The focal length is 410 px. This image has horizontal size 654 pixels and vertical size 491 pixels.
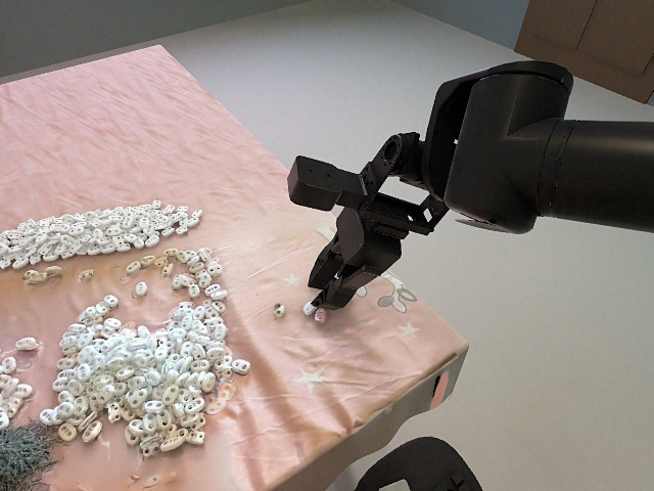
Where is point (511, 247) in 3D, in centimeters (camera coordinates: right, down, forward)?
(72.4, 0.6, 159.4)

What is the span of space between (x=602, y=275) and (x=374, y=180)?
4.794 ft

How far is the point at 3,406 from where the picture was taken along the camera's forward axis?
18.56 inches

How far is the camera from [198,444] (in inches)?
17.49

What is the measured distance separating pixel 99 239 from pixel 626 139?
0.669m

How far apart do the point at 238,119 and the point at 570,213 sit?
220.1cm

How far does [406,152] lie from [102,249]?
1.657 ft

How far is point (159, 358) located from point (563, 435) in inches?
44.58

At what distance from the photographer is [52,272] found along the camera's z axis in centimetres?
60.9

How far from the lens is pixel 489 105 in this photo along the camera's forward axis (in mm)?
319

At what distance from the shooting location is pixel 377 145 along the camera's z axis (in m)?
2.076

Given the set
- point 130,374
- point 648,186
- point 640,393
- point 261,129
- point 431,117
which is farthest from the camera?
point 261,129

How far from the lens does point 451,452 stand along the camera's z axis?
0.745m

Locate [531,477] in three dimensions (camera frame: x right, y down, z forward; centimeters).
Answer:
(53.3, 60.2, 105.6)

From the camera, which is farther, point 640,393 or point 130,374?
point 640,393

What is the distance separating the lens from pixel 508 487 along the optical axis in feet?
3.417

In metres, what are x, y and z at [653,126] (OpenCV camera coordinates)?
(0.212, -0.077, 0.264)

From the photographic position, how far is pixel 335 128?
219.3 cm

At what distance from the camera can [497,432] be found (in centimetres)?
113.2

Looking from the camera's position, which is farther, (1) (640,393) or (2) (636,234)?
(2) (636,234)

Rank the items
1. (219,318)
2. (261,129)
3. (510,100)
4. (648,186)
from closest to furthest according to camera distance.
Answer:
(648,186), (510,100), (219,318), (261,129)

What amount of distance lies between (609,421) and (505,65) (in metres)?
1.236

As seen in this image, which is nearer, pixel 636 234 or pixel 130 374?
pixel 130 374
